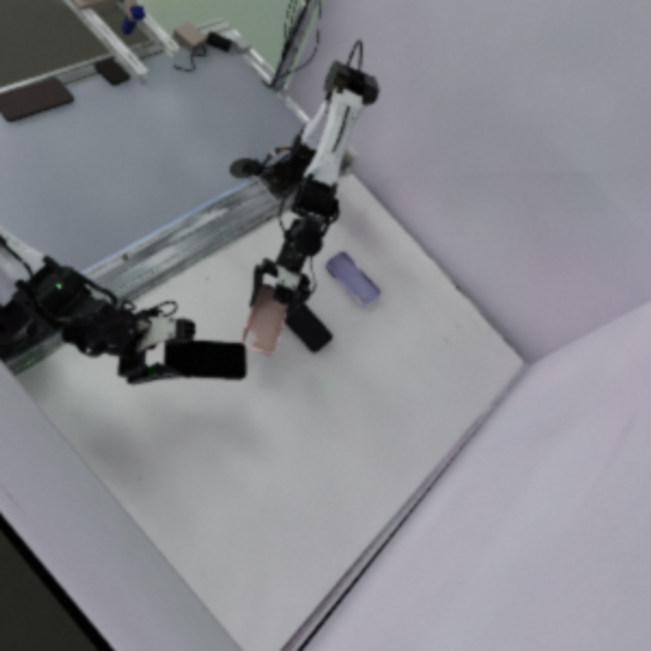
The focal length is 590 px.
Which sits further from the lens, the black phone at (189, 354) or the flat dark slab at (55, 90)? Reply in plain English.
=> In this photo, of the flat dark slab at (55, 90) and the black phone at (189, 354), the more distant one is the flat dark slab.
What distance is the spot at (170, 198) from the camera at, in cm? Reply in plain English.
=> The spot at (170, 198) is at a depth of 139cm.
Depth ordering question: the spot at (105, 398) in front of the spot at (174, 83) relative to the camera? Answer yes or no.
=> Yes
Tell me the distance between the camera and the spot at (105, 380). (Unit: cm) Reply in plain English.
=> The camera is separated from the spot at (105, 380) by 117cm.
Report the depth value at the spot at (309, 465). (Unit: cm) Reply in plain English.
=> The estimated depth of the spot at (309, 465) from the camera is 125cm.
